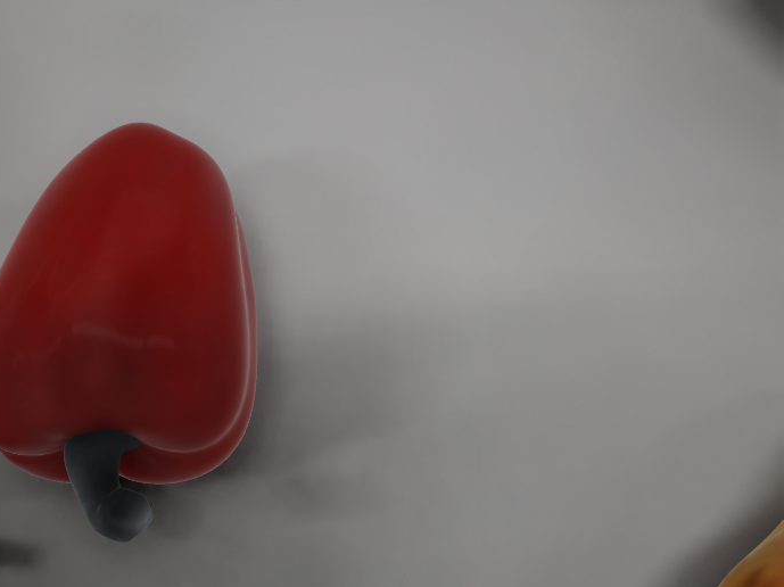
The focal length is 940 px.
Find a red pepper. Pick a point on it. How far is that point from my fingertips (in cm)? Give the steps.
Where the fingertips would meet: at (431, 503), depth ≈ 7.2 cm
Red pepper: at (147, 254), depth ≈ 19.1 cm
Forward = object depth − fingertip depth = 19.1 − 7.2 = 11.9 cm
Right of the fingertips ≈ -4.7 cm
Down from the fingertips ≈ -2.9 cm
Distance = √(forward² + right² + down²) = √(11.9² + (-4.7)² + (-2.9)²) = 13.1 cm
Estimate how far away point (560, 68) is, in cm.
25.8
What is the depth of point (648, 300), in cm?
23.0
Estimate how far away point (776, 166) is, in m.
0.239
